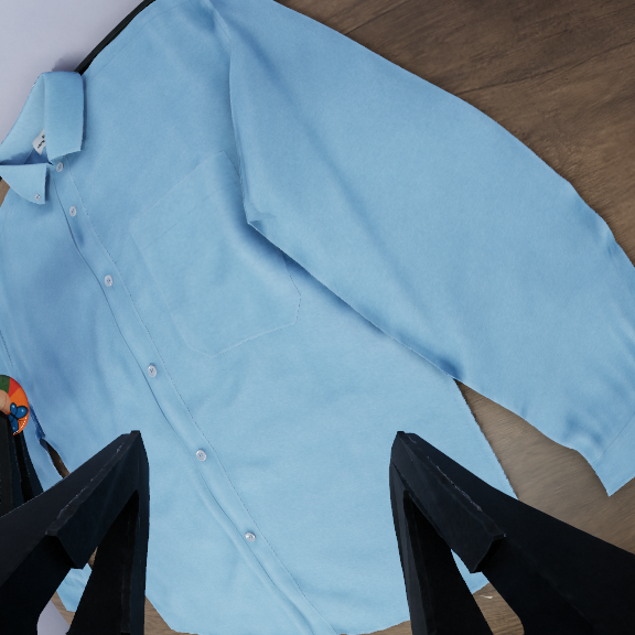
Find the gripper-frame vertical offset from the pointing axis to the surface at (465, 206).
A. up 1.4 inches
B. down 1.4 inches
A
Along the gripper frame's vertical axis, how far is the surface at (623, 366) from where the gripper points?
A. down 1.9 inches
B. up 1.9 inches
A
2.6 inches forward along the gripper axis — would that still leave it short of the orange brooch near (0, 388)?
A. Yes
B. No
A
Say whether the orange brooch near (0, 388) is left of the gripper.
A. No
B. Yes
B
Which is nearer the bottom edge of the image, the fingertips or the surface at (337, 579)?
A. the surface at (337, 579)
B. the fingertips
A
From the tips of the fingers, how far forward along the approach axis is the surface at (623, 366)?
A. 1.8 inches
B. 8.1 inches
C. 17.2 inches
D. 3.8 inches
D
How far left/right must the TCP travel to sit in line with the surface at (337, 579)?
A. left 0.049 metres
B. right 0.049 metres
B
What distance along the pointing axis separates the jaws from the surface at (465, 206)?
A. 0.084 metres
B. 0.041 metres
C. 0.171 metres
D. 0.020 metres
C
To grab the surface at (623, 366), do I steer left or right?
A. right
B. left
A
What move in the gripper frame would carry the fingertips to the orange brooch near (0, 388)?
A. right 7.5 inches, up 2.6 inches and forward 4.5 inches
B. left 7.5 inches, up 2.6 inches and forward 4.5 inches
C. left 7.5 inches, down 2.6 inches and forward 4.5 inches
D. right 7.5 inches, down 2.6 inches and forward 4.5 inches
C
